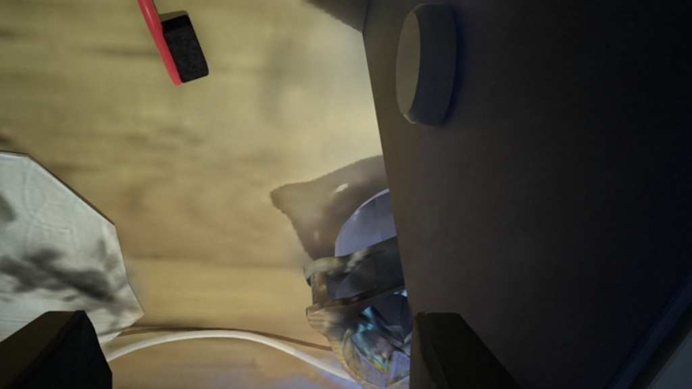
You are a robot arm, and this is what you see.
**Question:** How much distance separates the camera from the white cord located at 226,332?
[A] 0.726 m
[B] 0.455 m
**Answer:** B

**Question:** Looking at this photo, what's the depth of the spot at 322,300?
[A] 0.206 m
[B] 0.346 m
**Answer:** B

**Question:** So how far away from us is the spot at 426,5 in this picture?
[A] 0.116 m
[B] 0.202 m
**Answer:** B

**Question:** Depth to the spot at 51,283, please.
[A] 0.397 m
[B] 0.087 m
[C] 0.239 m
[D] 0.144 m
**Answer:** A

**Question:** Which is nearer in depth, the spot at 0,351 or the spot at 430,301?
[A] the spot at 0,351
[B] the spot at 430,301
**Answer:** A

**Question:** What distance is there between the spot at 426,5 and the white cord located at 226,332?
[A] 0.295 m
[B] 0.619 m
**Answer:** A

